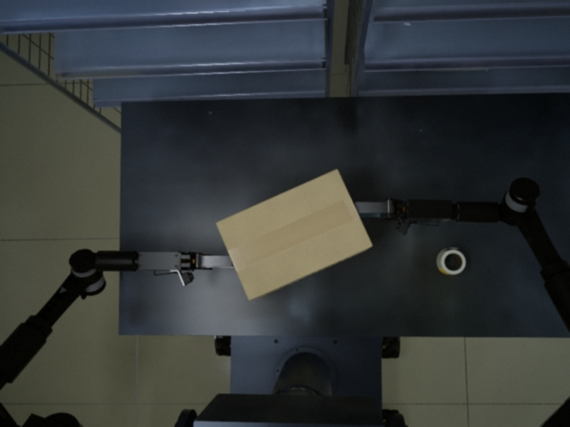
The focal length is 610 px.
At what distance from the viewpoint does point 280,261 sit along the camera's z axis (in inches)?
50.19

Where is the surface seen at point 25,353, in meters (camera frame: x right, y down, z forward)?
(-0.523, 0.282, 1.222)

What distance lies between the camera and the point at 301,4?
1222 mm

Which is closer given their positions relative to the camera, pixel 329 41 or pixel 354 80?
pixel 329 41

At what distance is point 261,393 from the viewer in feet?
6.275

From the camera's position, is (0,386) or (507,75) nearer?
(0,386)

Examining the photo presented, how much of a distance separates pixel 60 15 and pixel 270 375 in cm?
121.2

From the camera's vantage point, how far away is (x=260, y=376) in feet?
6.292

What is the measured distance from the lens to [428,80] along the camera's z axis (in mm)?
1752

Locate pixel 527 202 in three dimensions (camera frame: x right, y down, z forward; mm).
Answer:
(492, -22, 1231)

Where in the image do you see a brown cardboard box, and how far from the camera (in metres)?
(279,243), 1.279 metres

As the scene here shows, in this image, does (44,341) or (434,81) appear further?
(434,81)

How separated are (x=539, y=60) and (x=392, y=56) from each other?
361mm

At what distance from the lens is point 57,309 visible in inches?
51.25

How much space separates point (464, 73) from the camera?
1.748m

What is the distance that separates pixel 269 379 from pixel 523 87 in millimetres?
1161

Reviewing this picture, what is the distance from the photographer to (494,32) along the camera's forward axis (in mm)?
1495

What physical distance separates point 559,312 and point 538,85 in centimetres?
82.3
